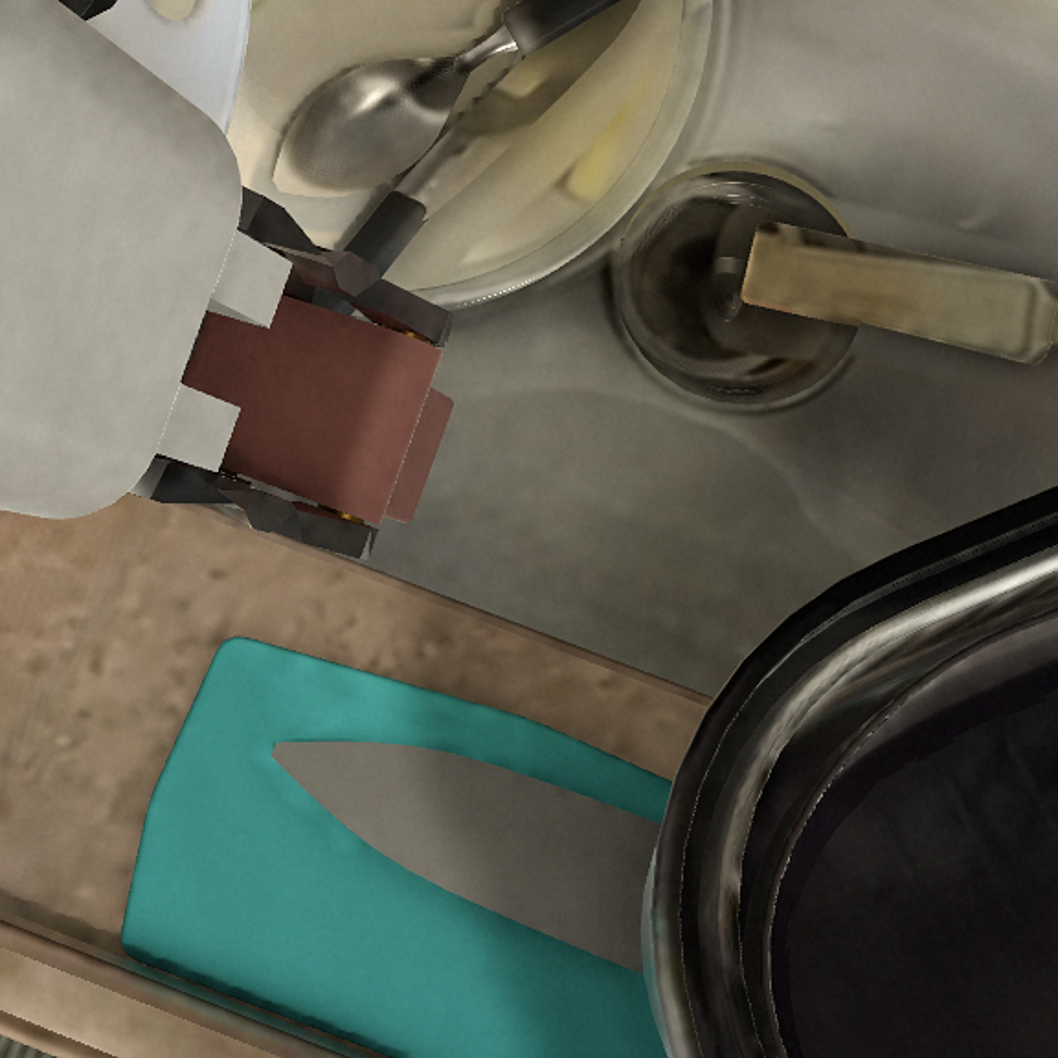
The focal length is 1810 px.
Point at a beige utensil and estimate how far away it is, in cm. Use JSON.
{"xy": [972, 300], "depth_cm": 59.7}
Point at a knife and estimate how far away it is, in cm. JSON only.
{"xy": [528, 829], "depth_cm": 42.2}
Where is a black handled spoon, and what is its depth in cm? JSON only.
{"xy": [379, 116], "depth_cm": 58.0}
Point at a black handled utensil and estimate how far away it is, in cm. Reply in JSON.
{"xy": [566, 63], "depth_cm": 56.8}
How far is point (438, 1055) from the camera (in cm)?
41.7
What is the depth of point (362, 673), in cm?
42.9
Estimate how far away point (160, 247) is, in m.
0.152
